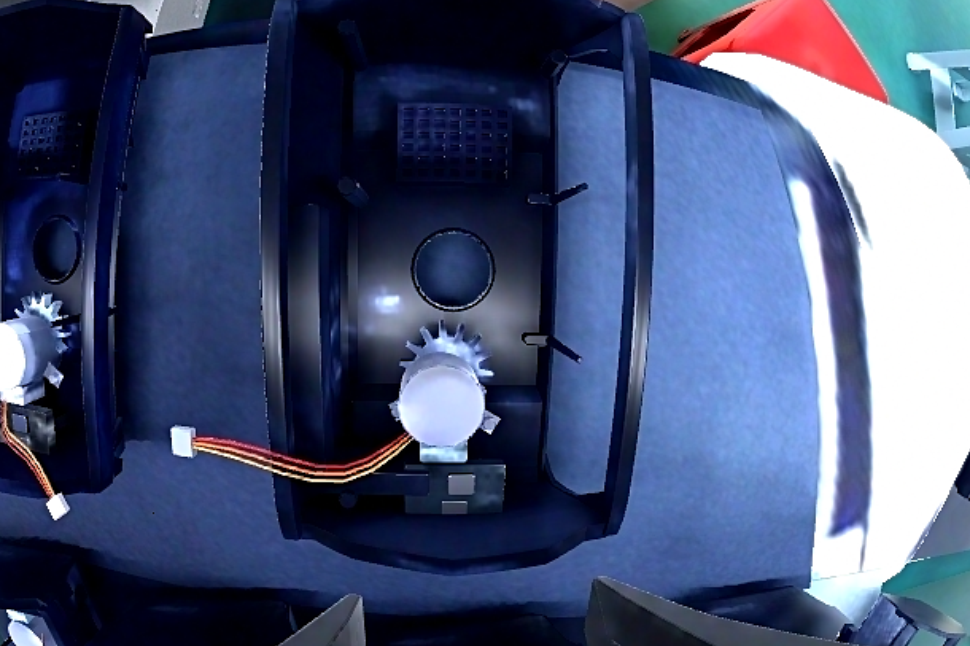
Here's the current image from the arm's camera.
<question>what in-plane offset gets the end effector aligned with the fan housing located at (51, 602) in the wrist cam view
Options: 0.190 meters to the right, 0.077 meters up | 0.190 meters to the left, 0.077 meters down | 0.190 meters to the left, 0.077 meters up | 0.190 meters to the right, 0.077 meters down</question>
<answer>0.190 meters to the left, 0.077 meters down</answer>
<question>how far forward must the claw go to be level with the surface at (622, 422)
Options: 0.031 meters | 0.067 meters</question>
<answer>0.067 meters</answer>
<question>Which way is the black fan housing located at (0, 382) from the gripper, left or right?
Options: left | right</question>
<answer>left</answer>
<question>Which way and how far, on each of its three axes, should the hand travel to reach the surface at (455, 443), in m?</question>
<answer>0.001 meters to the left, 0.010 meters up, 0.080 meters forward</answer>
